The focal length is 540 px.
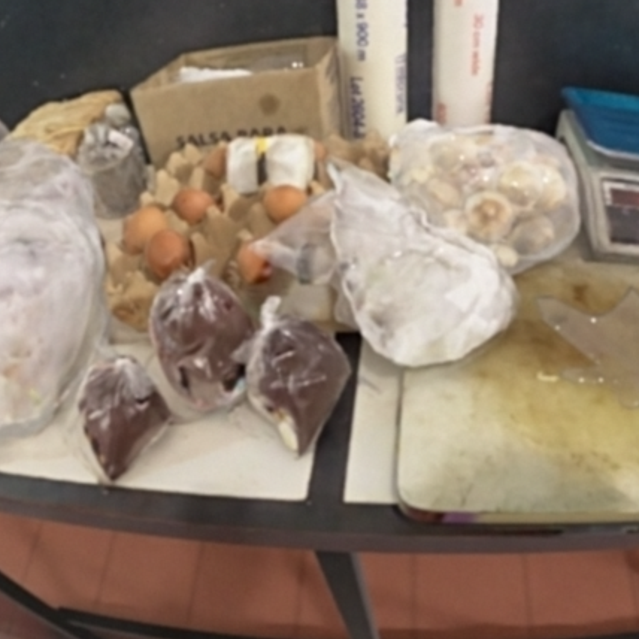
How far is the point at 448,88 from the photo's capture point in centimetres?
69.7

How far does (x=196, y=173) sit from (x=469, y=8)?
403 mm

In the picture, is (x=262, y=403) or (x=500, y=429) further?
(x=262, y=403)

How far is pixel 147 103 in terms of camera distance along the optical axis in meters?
0.665

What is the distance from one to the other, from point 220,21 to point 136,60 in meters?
0.158

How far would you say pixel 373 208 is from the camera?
1.289ft

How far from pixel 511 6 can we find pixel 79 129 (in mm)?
648

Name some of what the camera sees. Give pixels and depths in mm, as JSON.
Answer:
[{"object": "blue tray", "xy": [620, 127], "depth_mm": 610}]

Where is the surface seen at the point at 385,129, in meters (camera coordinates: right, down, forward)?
(0.087, -0.275, 0.744)

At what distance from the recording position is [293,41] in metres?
0.746

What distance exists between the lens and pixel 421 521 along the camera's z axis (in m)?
0.358

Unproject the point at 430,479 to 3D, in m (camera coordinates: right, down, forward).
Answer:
(0.076, 0.112, 0.360)

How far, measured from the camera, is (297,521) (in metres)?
0.373

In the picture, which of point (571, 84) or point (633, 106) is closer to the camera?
point (633, 106)

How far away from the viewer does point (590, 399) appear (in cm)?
39.1

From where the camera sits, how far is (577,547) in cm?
34.1

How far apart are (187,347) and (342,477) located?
15.2 cm

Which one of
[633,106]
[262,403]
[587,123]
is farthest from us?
[633,106]
